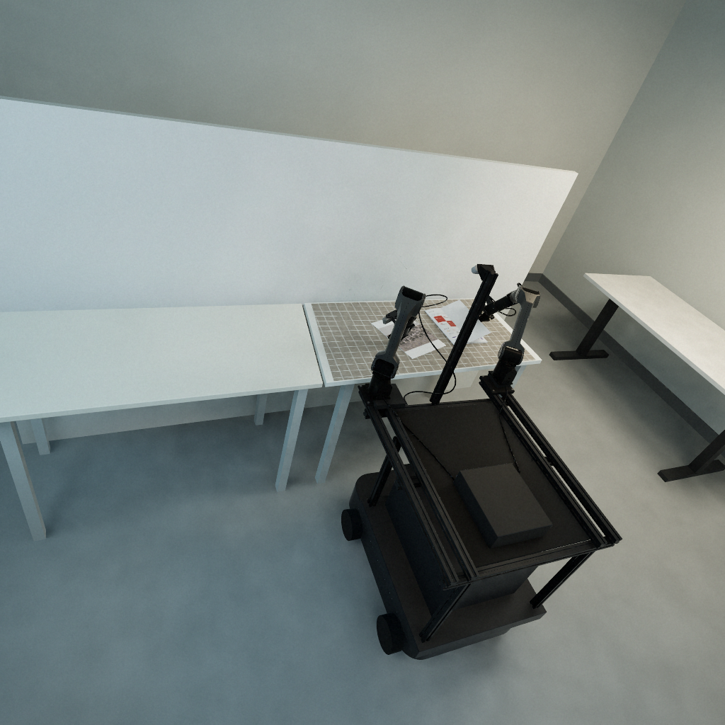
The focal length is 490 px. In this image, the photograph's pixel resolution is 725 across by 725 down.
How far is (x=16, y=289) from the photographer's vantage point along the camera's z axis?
5.902ft

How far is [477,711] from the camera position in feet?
6.083

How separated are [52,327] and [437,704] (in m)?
2.024

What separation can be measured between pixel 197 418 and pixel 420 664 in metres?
1.567

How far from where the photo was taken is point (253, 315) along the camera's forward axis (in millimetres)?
2183

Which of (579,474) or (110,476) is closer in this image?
(110,476)

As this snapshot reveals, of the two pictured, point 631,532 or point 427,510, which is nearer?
point 427,510

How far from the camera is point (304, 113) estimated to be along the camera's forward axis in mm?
3267

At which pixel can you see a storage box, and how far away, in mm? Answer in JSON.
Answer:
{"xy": [501, 489], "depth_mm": 1677}

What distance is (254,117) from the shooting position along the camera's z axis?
318.2 centimetres

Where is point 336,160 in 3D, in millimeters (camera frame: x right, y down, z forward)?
(-103, -807, 1950)

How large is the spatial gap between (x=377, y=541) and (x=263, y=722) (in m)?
0.727

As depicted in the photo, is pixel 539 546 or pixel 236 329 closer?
pixel 539 546

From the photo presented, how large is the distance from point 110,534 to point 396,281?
172.9 centimetres

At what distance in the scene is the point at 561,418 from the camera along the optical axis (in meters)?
3.383

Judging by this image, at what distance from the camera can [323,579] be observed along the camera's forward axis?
82.96 inches

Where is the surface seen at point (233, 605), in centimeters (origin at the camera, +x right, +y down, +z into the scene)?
(-51.1, 96.6, 194.0)

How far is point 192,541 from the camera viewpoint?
209.8 cm
